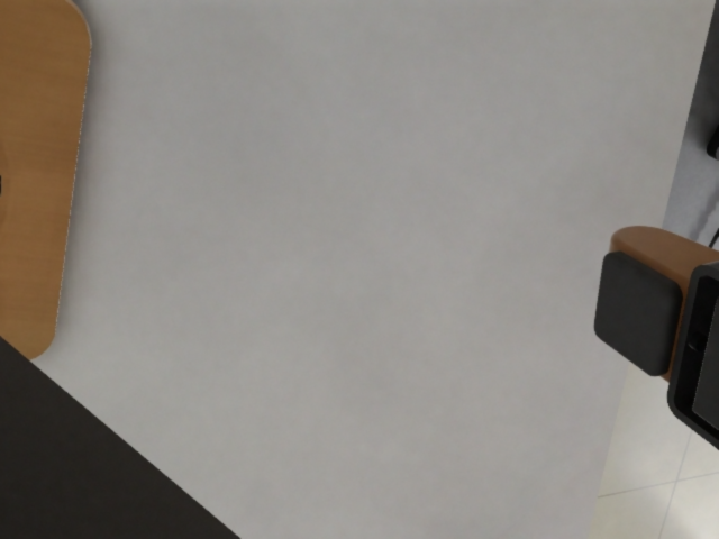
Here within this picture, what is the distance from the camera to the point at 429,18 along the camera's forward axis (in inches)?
11.49

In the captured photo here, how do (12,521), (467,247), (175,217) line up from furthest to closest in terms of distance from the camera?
(467,247)
(175,217)
(12,521)

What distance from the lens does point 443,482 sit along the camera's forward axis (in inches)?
16.54

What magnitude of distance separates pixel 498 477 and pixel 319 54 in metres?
0.267

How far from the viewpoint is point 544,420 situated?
0.418m

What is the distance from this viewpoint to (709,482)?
1.768m

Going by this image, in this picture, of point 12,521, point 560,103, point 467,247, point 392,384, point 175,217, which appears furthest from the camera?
point 392,384

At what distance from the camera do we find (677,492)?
1754 mm

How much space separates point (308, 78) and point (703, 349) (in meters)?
0.190

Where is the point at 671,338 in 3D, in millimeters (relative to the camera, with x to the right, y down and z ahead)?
(64, 14, 152)

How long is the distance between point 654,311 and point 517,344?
236 mm

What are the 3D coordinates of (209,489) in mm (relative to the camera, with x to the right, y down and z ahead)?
(-76, 111, 377)

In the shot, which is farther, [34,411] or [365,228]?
[365,228]

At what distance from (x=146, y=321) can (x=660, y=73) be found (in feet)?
0.826

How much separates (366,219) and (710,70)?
0.580 meters

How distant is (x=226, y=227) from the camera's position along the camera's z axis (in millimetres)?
311

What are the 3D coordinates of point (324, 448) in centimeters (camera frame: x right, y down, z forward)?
(-1.8, 9.3, 38.4)

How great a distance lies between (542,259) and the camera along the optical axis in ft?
1.192

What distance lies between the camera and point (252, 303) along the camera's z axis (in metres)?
0.332

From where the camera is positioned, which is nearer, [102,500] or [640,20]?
[102,500]

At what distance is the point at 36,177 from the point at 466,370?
0.224 m

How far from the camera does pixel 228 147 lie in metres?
0.295

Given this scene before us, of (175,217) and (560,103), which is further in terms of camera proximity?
(560,103)
